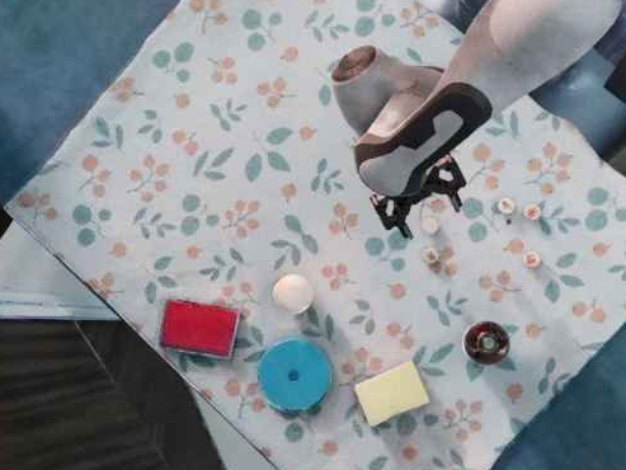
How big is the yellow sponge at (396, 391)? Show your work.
Real size ≈ 10.1 cm
Edges: (361, 406), (421, 381)
Apparent size = √((421 − 361)² + (406 − 381)²) = 65 px
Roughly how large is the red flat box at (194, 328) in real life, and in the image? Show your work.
Real size ≈ 12.3 cm
Edges: (161, 322), (234, 335)
Apparent size = √((234 − 161)² + (335 − 322)²) = 74 px
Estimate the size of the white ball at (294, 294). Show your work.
Real size ≈ 6.3 cm
Edges: (273, 294), (313, 294)
Apparent size = 313 − 273 = 40 px
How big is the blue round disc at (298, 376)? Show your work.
Real size ≈ 11.8 cm
Edges: (257, 376), (331, 376)
Apparent size = 331 − 257 = 74 px
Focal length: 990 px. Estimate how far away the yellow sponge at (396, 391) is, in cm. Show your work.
Distance from the camera = focal length × real size ÷ apparent size = 990 × 10.1 ÷ 65 = 153.8 cm
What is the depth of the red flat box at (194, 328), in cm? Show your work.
Distance from the camera = focal length × real size ÷ apparent size = 990 × 12.3 ÷ 74 = 164.6 cm
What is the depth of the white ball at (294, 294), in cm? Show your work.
Distance from the camera = focal length × real size ÷ apparent size = 990 × 6.3 ÷ 40 = 155.9 cm
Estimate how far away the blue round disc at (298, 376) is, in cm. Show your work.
Distance from the camera = focal length × real size ÷ apparent size = 990 × 11.8 ÷ 74 = 157.9 cm
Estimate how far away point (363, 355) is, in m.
1.583
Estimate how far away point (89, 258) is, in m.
1.660
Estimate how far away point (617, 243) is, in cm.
153.1
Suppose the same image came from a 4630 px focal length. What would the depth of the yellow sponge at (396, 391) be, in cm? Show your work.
Distance from the camera = focal length × real size ÷ apparent size = 4630 × 10.1 ÷ 65 = 719.4 cm
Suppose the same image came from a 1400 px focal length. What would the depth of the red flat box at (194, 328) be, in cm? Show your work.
Distance from the camera = focal length × real size ÷ apparent size = 1400 × 12.3 ÷ 74 = 232.7 cm
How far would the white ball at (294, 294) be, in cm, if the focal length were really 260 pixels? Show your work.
Distance from the camera = focal length × real size ÷ apparent size = 260 × 6.3 ÷ 40 = 41.0 cm
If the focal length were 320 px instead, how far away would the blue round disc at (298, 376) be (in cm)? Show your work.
Distance from the camera = focal length × real size ÷ apparent size = 320 × 11.8 ÷ 74 = 51.0 cm
